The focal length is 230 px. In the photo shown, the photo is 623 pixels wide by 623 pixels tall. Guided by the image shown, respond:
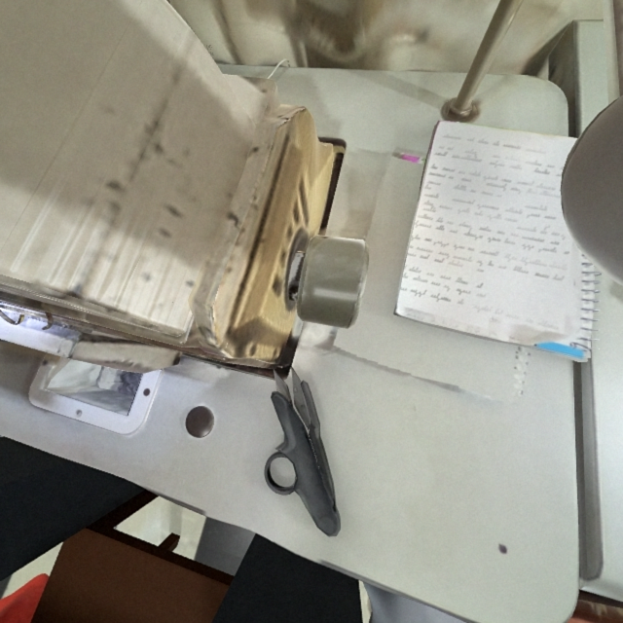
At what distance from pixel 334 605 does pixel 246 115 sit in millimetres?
432

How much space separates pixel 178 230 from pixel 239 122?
63 mm

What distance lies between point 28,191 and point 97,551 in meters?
0.723

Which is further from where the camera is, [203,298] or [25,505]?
[25,505]

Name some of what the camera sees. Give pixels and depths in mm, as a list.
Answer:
- white scrap tray (115, 415): 224 mm
- dark gray thread snips (310, 491): 179 mm
- sewing machine handwheel (325, 284): 140 mm
- white spiral notebook (493, 268): 199 mm

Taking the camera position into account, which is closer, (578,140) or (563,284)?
(578,140)

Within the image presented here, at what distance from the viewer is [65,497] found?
1.246 feet

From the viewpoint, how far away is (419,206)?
0.223 meters

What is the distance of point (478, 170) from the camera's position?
221mm

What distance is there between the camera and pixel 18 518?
1.058ft

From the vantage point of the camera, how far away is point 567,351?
17.5 cm

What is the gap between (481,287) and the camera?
0.196 metres

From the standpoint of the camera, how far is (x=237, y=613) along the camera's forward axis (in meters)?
0.220

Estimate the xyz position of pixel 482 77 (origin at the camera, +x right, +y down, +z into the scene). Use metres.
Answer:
(0.160, -0.219, 0.220)

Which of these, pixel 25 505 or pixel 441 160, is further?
pixel 25 505

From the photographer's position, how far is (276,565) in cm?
28.0

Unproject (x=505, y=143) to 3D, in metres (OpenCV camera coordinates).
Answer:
(0.183, -0.158, 0.222)

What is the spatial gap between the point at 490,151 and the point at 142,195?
0.950ft
